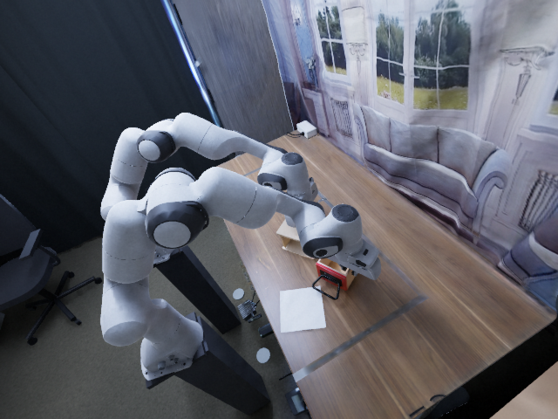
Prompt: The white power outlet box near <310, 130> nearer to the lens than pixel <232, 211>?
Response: no

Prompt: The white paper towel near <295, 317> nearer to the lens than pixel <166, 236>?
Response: no

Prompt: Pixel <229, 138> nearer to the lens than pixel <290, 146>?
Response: yes

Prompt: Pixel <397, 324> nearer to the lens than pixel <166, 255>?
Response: yes

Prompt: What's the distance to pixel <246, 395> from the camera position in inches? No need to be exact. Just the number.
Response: 53

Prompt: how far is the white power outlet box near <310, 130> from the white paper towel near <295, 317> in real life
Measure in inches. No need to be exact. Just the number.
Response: 44

